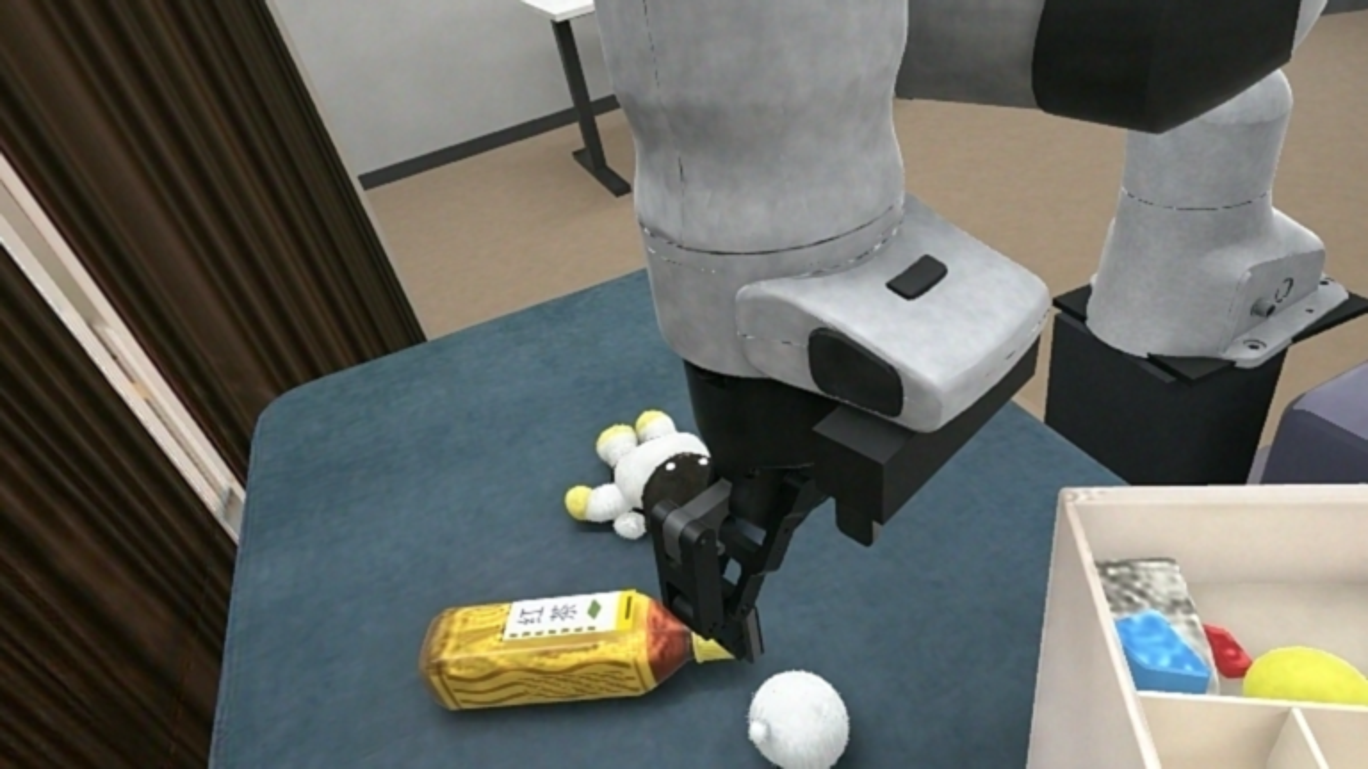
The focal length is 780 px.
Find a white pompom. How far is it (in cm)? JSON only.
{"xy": [802, 700], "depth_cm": 45.7}
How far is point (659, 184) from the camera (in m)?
0.23
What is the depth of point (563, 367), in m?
0.90
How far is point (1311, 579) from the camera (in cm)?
28.8
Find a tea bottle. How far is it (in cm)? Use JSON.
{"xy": [471, 673], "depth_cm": 52.2}
